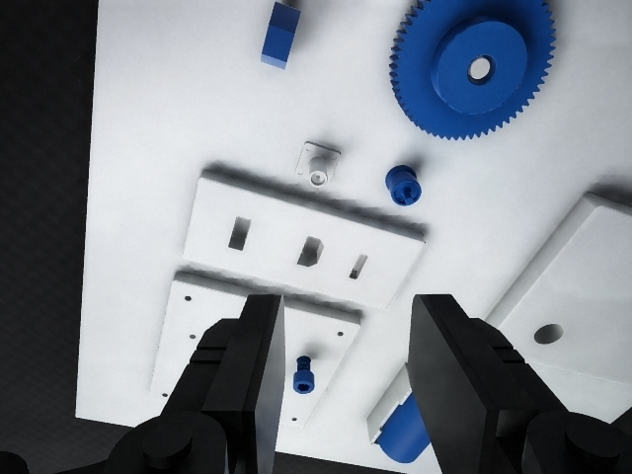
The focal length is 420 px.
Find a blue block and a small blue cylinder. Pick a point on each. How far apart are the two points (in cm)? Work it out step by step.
Blue block: pixel (283, 26), depth ≈ 14.5 cm
Small blue cylinder: pixel (305, 386), depth ≈ 25.2 cm
Offset across the image ≈ 16.2 cm
Depth offset = 25.2 - 14.5 = 10.7 cm
Total distance = sqrt(offset across the image^2 + depth offset^2) = sqrt(16.2^2 + 10.7^2) = 19.4 cm
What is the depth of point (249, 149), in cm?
19.4
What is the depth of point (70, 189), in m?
0.21
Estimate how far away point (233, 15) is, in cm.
16.4
